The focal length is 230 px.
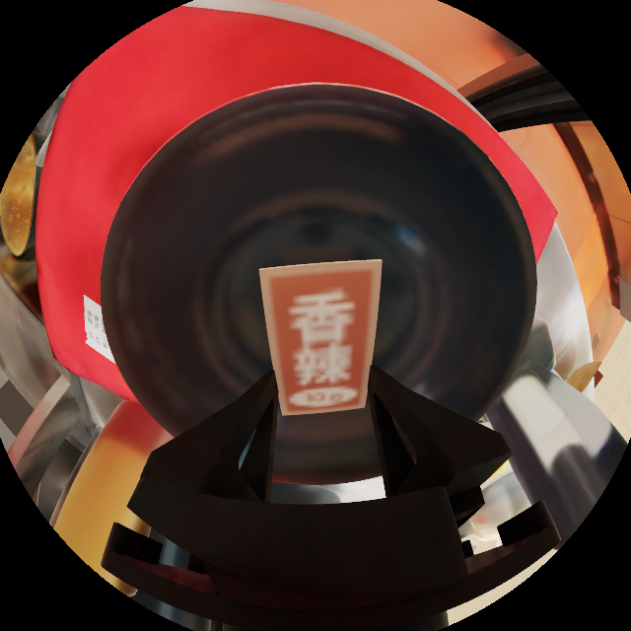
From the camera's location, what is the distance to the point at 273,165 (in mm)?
74

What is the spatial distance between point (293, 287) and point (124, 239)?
69mm

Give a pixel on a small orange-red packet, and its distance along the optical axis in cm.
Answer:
(307, 337), 10.2 cm

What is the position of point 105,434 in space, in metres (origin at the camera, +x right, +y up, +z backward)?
(-0.192, -0.109, -0.131)

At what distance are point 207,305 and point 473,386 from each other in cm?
16.1

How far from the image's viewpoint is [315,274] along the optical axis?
0.291 ft

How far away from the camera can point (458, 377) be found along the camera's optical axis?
0.117 m

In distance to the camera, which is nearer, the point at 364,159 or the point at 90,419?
the point at 364,159

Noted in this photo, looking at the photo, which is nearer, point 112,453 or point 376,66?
point 376,66

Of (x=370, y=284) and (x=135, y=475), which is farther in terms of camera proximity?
(x=135, y=475)

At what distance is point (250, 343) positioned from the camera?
139mm

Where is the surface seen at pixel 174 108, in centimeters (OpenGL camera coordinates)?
(-7.8, 11.4, -7.5)

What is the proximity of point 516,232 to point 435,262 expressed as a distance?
2.17 inches

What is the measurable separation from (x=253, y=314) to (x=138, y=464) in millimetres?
173

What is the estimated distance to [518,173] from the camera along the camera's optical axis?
0.089 m

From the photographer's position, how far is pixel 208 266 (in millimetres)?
116

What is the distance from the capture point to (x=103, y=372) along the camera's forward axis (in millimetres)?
160

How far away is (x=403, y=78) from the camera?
7.0 cm
